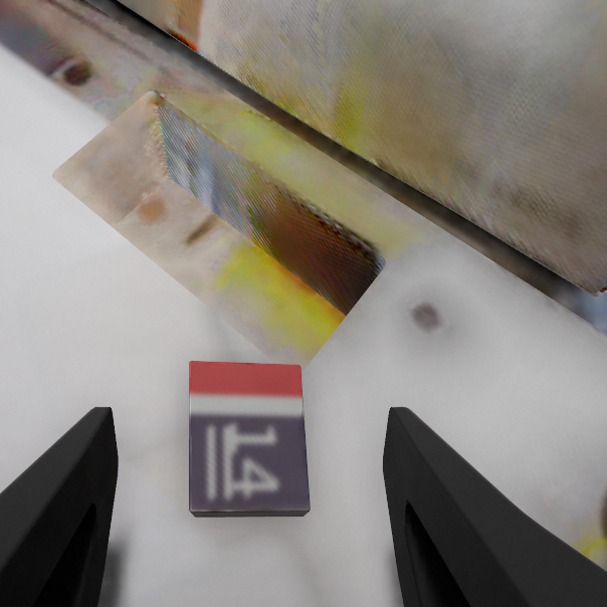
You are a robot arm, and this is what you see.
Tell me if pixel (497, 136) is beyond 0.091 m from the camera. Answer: Yes.
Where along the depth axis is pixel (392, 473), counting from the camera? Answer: 0.107 m.
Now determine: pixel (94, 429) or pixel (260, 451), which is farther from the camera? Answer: Pixel (260, 451).
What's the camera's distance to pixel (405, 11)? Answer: 0.115 m.
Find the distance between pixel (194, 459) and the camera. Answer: 0.121 m.
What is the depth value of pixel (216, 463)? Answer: 0.121 m.
